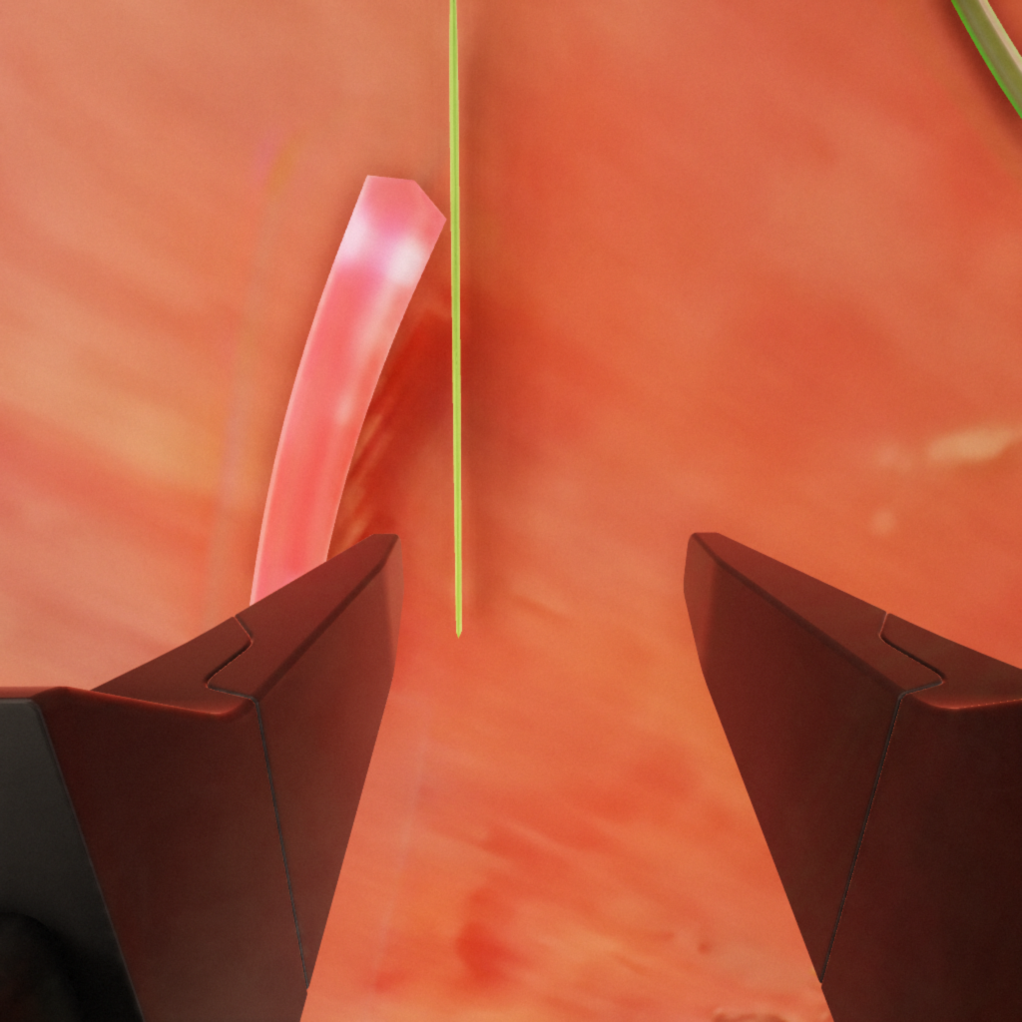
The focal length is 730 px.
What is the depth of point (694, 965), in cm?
18.4
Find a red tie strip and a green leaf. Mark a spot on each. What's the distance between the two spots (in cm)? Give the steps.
Red tie strip: pixel (360, 289), depth ~ 10.6 cm
Green leaf: pixel (455, 317), depth ~ 11.4 cm
Difference across the image ~ 1.3 cm
Depth difference = 11.4 - 10.6 = 0.8 cm
Total distance = sqrt(difference across the image**2 + depth difference**2) = sqrt(1.3**2 + 0.8**2) = 1.5 cm
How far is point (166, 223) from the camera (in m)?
0.11
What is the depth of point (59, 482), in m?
0.13
